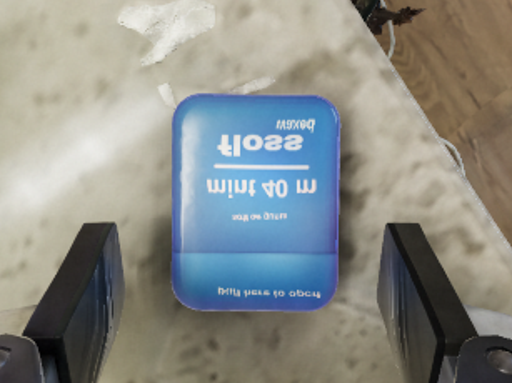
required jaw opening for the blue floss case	3.9 cm
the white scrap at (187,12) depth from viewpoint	13.6 cm
